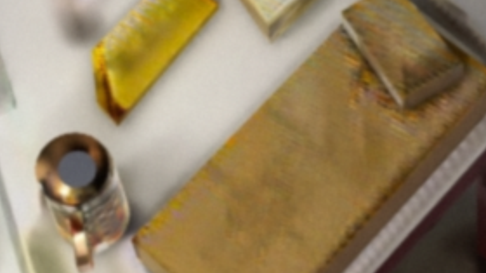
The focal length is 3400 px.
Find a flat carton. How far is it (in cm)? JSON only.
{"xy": [311, 178], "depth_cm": 396.5}
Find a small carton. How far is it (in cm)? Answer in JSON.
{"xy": [405, 51], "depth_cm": 396.6}
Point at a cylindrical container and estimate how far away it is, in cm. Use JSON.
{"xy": [99, 221], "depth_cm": 395.0}
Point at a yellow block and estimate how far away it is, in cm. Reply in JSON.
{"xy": [170, 21], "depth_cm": 410.5}
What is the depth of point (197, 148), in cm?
406.8
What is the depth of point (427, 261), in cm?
478.6
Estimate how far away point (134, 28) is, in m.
4.104
